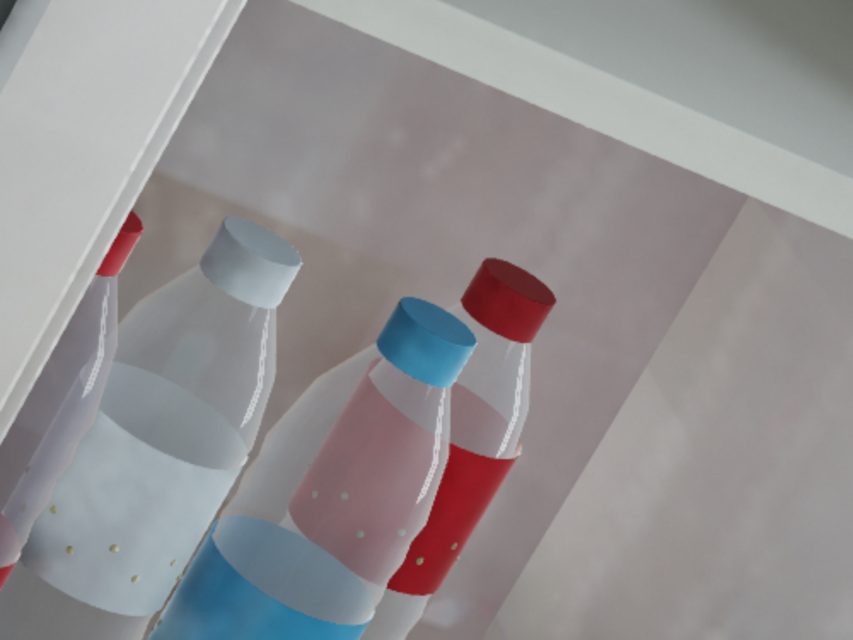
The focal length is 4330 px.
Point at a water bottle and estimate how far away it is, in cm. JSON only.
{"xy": [372, 420], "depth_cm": 143.3}
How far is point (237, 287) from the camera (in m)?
1.413
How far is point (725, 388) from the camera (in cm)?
162.6
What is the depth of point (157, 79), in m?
1.224
